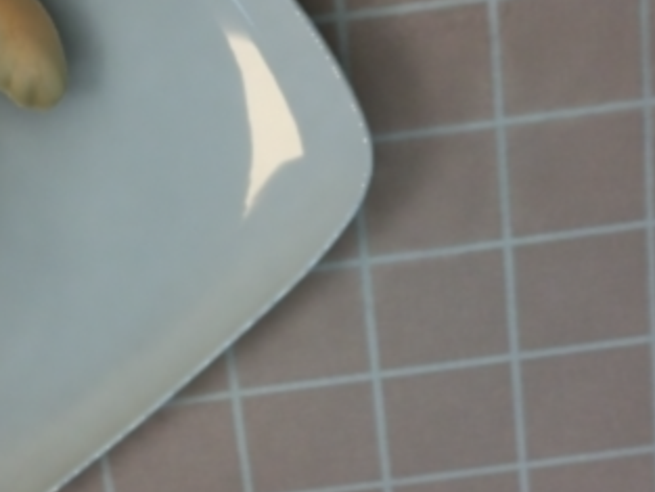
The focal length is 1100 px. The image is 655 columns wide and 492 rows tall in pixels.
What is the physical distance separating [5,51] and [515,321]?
0.611 ft

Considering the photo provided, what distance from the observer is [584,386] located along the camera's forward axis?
0.382m

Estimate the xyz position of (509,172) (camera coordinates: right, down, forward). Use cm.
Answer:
(5.8, -2.3, 36.3)

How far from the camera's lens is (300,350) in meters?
0.369

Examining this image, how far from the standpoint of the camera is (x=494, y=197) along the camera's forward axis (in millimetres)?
364

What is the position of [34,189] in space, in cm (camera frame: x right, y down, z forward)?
(-9.2, -1.8, 34.0)

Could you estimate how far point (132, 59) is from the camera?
33.6cm

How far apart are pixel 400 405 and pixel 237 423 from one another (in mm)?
56

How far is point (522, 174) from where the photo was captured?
364 mm

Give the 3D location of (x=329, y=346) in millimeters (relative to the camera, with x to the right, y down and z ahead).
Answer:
(0, 34, 369)

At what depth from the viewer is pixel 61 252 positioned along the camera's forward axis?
34.6 centimetres

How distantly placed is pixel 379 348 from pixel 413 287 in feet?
0.077

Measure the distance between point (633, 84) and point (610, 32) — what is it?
0.018 m

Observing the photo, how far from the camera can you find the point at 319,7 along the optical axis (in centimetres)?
34.5

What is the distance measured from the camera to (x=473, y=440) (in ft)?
1.255

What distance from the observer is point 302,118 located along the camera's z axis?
336 millimetres
